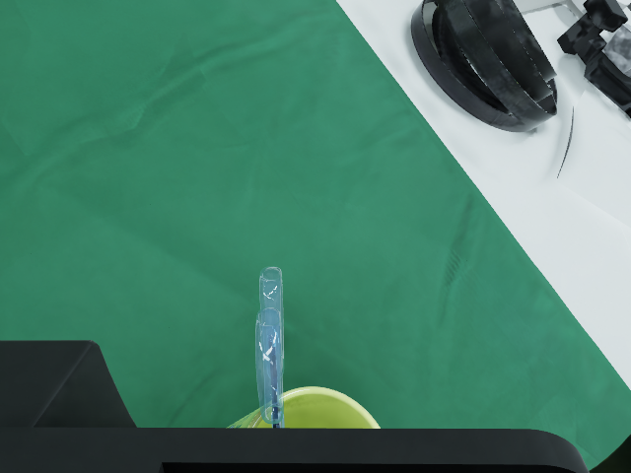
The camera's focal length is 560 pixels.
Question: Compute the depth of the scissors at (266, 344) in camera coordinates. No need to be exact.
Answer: 0.20 m

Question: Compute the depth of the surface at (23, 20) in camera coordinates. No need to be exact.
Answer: 0.41 m

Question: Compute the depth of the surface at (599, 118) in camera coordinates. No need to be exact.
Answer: 0.84 m

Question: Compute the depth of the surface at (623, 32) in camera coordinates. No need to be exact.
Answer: 0.83 m

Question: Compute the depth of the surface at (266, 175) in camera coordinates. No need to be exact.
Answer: 0.45 m

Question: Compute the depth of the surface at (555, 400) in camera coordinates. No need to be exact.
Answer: 0.49 m

